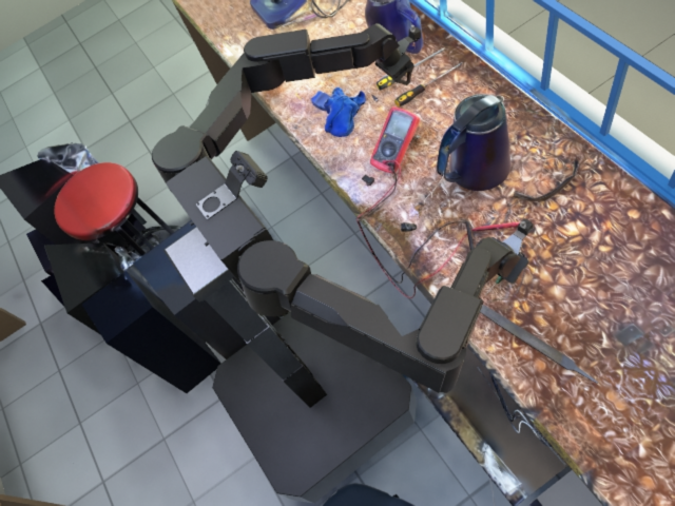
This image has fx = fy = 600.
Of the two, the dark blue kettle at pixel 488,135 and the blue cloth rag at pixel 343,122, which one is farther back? blue cloth rag
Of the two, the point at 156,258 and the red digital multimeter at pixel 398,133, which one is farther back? point at 156,258
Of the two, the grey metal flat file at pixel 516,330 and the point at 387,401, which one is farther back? point at 387,401
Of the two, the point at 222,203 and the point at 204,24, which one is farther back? point at 204,24
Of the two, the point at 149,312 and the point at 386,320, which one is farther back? point at 149,312
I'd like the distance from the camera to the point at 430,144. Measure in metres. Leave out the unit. 1.70
